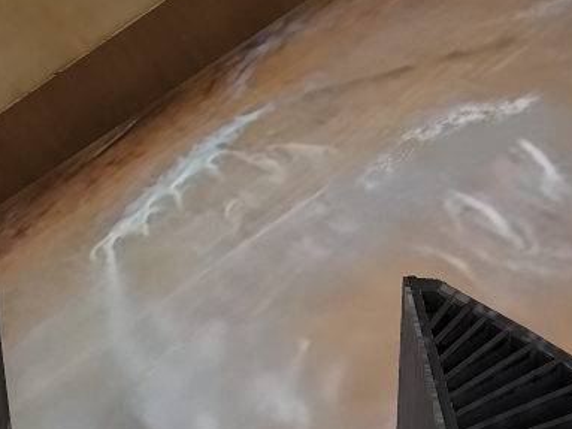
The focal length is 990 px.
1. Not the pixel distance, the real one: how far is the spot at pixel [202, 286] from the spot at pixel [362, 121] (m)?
The distance is about 0.091 meters.
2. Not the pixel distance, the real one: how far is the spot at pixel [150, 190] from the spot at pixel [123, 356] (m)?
The distance is about 0.089 meters.
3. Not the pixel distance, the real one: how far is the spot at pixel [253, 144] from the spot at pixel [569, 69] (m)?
The distance is about 0.130 meters.
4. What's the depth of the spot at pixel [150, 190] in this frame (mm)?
Roughly 423 millimeters from the viewpoint.
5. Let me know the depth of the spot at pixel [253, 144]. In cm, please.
The spot at pixel [253, 144] sits about 41.2 centimeters away.
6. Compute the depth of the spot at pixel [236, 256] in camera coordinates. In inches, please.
That's 14.5 inches.
